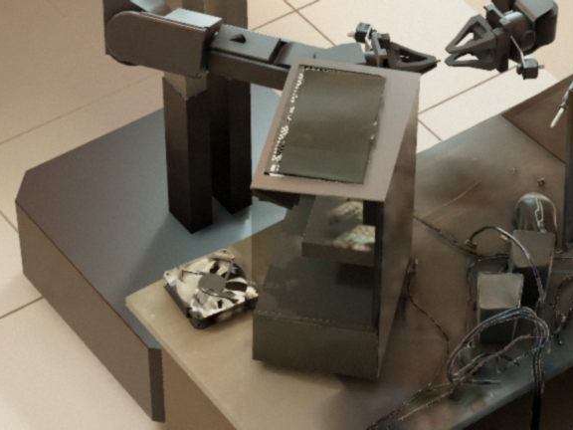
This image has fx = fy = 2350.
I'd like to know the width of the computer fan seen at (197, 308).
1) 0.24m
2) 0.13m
2
